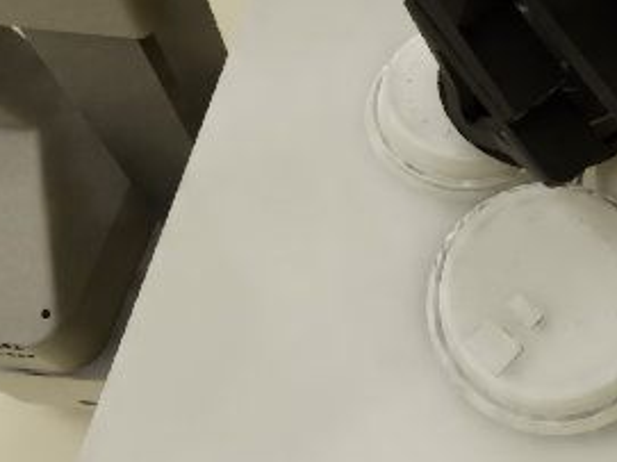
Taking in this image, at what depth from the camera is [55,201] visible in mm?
866

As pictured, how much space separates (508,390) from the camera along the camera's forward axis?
0.666ft

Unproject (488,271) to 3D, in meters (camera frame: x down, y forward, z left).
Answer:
(0.014, 0.216, -0.059)

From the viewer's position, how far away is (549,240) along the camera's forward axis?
0.21 metres

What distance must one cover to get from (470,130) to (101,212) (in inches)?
29.32

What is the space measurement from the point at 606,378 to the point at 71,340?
79.1 cm

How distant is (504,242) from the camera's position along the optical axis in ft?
0.71

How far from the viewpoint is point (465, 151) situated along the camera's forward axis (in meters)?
0.24

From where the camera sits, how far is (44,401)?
1127 millimetres

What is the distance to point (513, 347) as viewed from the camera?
8.06 inches

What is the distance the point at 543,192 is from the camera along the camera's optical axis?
21.7 centimetres

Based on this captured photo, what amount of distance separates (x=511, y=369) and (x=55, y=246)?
73.8 cm

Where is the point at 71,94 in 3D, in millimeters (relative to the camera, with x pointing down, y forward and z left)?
(-136, 727, 219)

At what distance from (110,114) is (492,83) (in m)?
0.64
